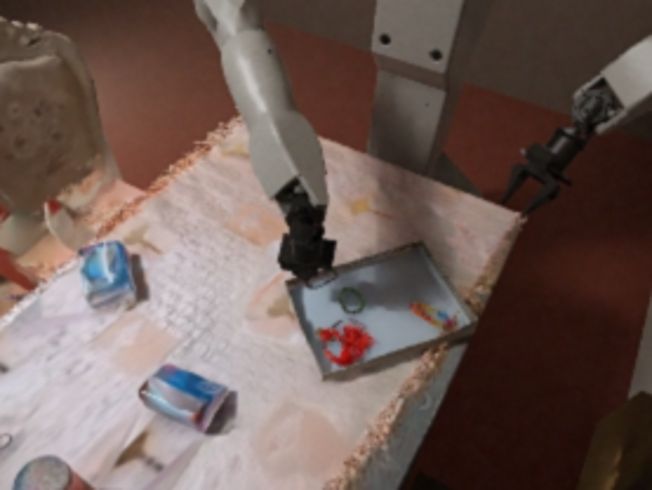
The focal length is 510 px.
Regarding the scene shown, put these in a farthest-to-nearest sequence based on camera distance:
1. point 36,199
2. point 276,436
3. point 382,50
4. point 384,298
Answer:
point 36,199 > point 382,50 > point 384,298 > point 276,436

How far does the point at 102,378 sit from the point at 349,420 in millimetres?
475

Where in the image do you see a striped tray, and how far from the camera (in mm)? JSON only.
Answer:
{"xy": [410, 281], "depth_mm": 1109}

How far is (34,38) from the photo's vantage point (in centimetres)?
132.6

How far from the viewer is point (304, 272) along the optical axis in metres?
0.943

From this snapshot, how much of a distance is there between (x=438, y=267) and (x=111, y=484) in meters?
0.755

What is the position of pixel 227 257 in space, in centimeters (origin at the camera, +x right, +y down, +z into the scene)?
(-22.4, 3.1, 113.0)

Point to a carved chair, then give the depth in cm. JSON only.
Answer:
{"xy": [60, 170], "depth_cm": 148.8}

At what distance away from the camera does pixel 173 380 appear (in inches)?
34.60

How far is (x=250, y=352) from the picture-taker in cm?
98.3

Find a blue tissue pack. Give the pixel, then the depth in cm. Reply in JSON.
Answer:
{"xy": [102, 262], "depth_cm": 103.5}

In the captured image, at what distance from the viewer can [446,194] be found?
1288 millimetres

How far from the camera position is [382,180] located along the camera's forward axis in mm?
1311

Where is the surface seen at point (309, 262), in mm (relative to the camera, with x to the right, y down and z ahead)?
(-31, 34, 923)

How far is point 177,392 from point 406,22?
86.7 cm

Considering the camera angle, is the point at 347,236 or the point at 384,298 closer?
the point at 384,298

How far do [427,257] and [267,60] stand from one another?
0.539 m

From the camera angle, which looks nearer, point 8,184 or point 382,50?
point 382,50

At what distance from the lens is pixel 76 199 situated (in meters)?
1.567

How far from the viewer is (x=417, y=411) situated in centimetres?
92.6
